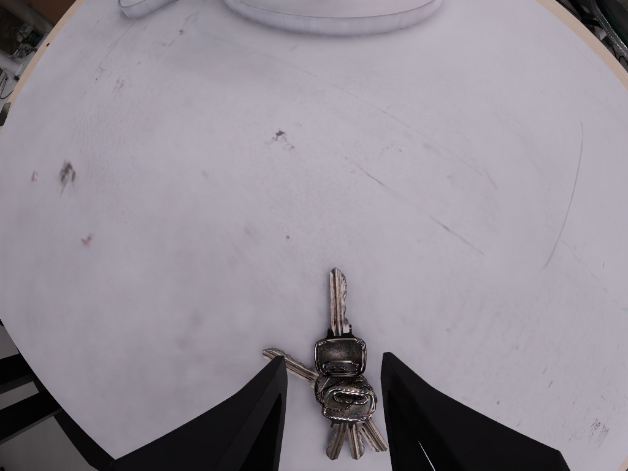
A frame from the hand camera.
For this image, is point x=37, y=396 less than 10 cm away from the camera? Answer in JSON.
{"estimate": false}
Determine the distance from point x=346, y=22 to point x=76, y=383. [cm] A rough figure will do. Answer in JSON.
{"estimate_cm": 29}
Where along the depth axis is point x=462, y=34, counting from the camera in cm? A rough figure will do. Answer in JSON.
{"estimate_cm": 13}
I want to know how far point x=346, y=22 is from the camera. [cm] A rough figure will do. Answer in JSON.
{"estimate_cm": 12}
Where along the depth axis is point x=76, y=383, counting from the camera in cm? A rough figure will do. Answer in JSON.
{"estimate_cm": 13}
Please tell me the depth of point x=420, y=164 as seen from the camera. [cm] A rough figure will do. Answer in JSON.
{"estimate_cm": 13}
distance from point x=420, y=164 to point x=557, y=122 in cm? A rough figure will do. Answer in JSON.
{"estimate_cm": 11}
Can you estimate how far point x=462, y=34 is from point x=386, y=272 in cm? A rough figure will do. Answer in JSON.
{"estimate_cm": 16}
